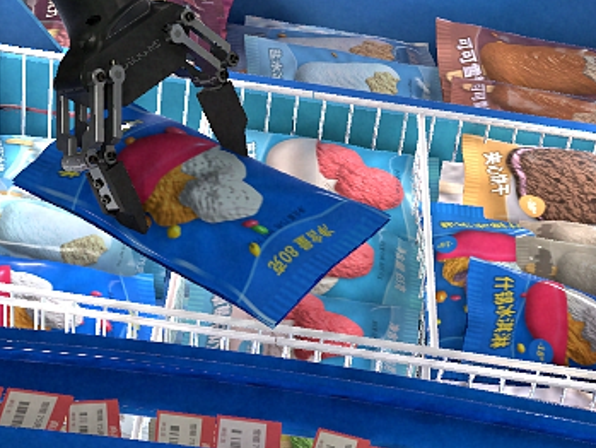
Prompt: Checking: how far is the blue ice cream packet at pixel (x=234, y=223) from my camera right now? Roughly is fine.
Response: 114 cm

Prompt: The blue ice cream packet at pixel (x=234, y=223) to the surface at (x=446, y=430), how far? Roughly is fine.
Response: 17 cm

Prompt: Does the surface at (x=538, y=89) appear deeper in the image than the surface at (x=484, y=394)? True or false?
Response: True

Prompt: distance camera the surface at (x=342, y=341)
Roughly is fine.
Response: 141 cm

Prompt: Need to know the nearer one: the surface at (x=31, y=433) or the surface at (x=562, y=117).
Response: The surface at (x=31, y=433)

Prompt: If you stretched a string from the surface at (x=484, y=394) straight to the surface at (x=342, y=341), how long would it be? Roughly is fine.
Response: 25 cm

